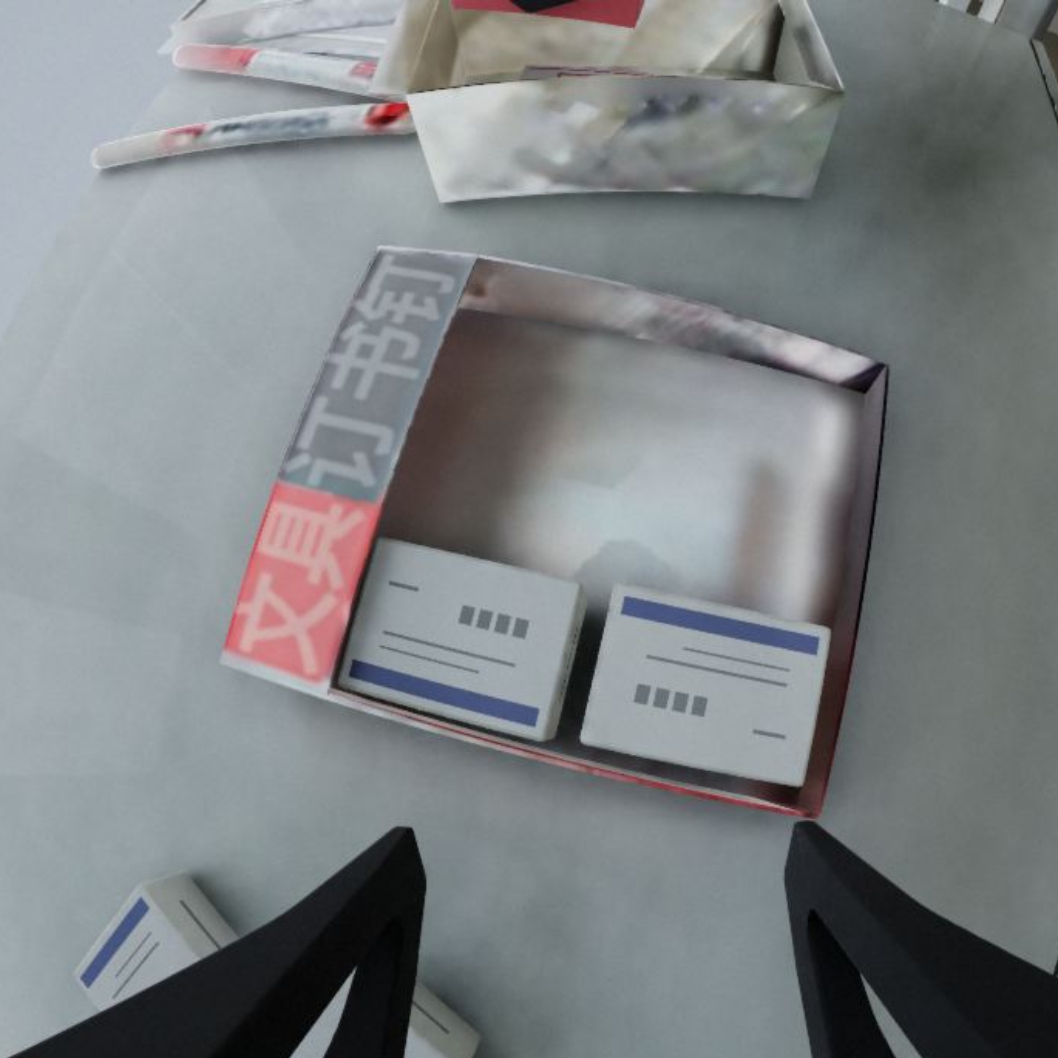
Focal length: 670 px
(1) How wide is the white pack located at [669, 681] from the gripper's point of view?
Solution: 5.4 cm
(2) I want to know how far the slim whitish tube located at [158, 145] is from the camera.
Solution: 21.8 cm
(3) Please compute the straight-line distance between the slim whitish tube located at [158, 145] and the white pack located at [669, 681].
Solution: 33.9 cm
